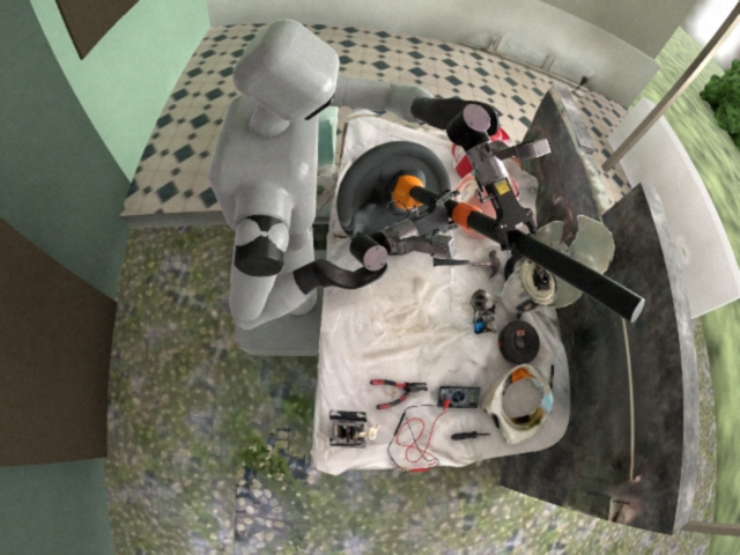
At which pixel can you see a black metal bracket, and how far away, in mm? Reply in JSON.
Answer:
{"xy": [345, 430], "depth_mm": 831}

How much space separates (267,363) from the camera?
1605mm

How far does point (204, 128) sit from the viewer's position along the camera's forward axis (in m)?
1.94

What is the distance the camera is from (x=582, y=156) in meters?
1.30

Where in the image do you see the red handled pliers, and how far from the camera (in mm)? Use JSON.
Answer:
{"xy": [407, 385], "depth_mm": 972}

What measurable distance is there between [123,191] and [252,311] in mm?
1694

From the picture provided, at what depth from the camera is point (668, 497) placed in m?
0.53

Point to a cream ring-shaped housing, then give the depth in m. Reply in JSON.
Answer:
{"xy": [528, 428], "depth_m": 0.927}

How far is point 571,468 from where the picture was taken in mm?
1006

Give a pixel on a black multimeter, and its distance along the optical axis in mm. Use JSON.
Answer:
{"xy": [454, 394], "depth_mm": 963}

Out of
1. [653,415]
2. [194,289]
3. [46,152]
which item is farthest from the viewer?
[194,289]

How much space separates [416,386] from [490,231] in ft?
1.78

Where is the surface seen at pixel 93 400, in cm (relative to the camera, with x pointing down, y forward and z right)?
(63.9, 124.0, -143.8)

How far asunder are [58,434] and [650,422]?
228.0 cm

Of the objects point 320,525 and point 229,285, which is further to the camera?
point 229,285

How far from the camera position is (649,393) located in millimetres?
749

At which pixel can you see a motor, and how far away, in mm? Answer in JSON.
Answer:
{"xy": [485, 323], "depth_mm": 1047}

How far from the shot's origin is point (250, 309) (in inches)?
26.64

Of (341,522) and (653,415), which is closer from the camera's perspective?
(653,415)

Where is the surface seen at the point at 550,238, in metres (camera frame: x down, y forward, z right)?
(-0.146, 1.134, 0.682)

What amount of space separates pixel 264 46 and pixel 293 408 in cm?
153.2

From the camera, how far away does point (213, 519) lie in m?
1.25
